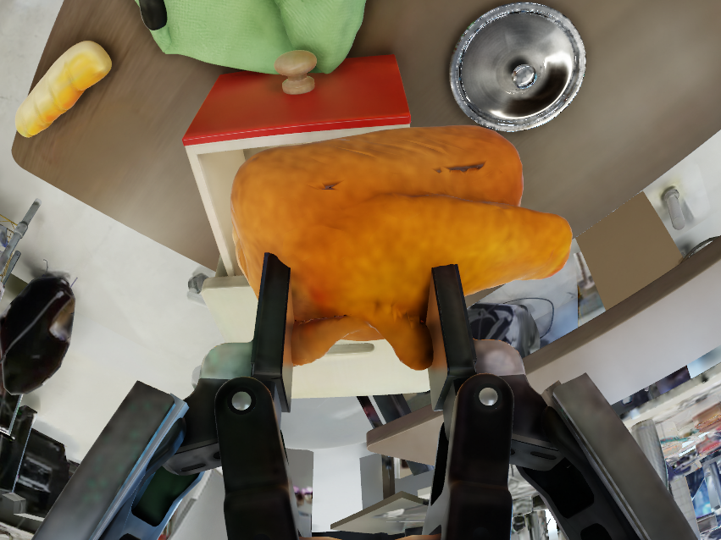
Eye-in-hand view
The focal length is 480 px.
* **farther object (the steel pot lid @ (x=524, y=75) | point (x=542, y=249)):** The steel pot lid @ (x=524, y=75).
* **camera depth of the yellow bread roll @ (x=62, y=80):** 25.1 cm.
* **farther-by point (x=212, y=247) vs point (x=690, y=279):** 14.7 cm.
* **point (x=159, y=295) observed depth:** 160.8 cm.
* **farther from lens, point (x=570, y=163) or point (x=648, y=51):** Point (x=570, y=163).
